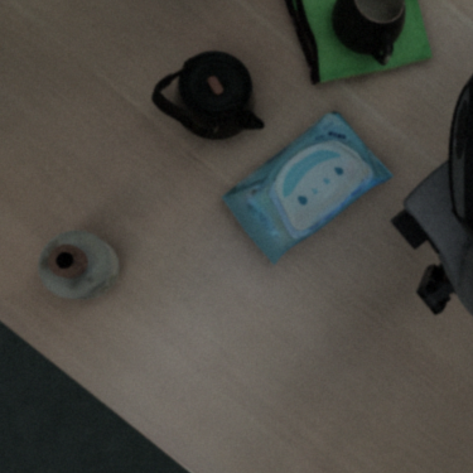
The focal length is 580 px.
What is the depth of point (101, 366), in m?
0.612
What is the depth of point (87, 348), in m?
0.614
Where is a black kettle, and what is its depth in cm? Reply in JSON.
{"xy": [201, 126], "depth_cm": 58.0}
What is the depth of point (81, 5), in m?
0.689
